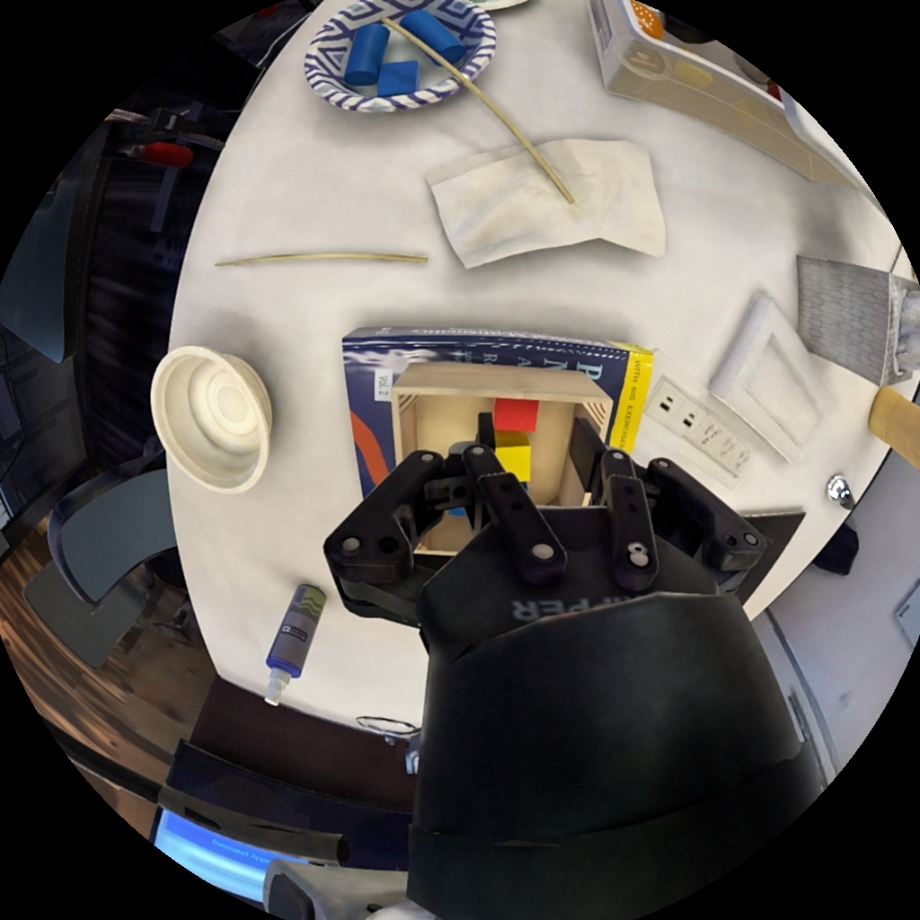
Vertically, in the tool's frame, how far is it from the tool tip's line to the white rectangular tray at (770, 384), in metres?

up 0.013

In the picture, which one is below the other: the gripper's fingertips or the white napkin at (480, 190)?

the gripper's fingertips

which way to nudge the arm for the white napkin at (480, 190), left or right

left

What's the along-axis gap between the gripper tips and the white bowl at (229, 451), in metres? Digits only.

0.111

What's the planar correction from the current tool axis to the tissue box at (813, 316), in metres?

right 0.340, then up 0.106

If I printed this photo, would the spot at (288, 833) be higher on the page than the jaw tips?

no

